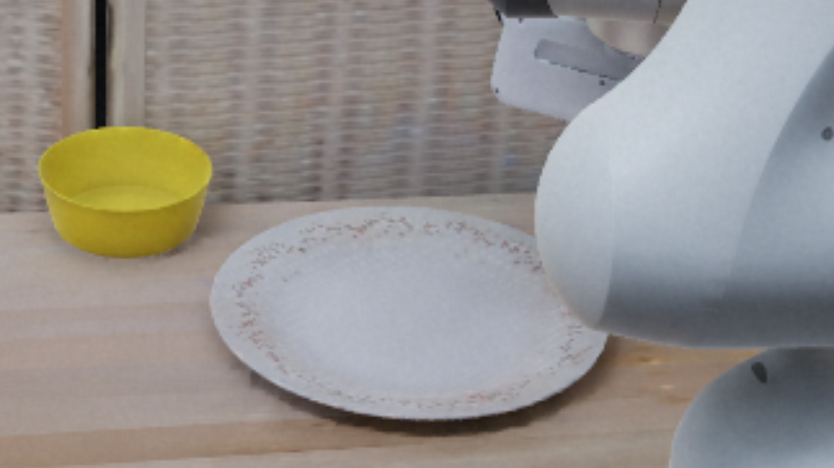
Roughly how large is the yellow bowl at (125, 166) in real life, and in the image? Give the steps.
Real size ~ 11.0 cm
Edges: (43, 192), (206, 192)
Size in the image = 206 - 43 = 163 px
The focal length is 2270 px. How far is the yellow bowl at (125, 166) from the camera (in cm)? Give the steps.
Distance = focal length * real size / size in the image = 2270 * 11.0 / 163 = 153.2 cm
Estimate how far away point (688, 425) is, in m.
1.017
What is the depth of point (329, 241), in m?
1.581
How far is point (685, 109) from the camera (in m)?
0.902
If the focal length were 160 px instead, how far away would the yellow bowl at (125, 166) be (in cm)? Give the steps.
Distance = focal length * real size / size in the image = 160 * 11.0 / 163 = 10.8 cm
